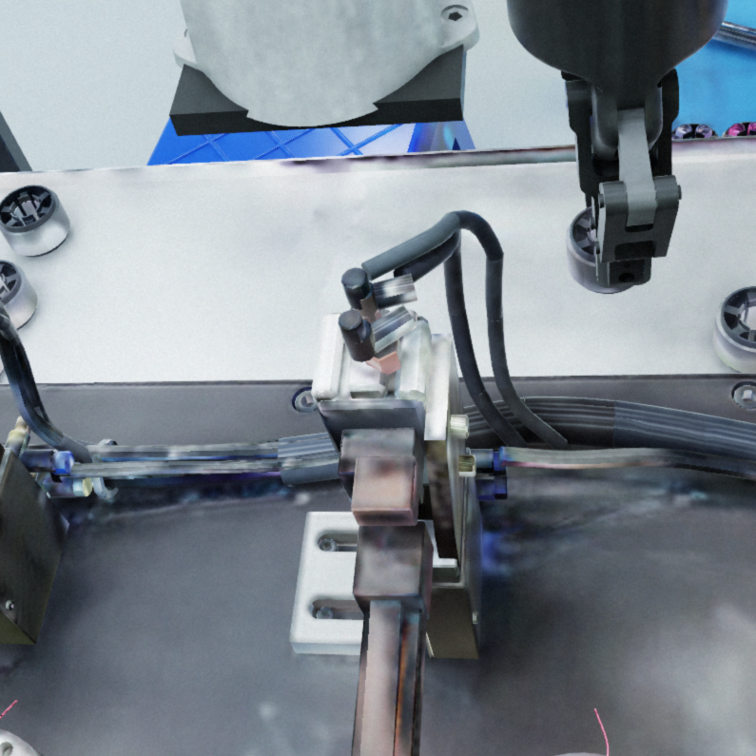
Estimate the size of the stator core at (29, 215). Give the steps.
Physical size: about 4.0 cm
Endpoints: (14, 190), (51, 251)
Apparent size = sqrt((51 - 14)^2 + (251 - 190)^2) = 71 px
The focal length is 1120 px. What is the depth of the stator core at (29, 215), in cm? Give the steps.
Depth = focal length * physical size / apparent size = 1120 * 4.0 / 71 = 63.1 cm
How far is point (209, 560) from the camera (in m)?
0.466
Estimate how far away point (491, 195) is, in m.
0.593
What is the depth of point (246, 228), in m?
0.605
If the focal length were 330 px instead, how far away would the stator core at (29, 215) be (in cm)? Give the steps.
Depth = focal length * physical size / apparent size = 330 * 4.0 / 71 = 18.6 cm
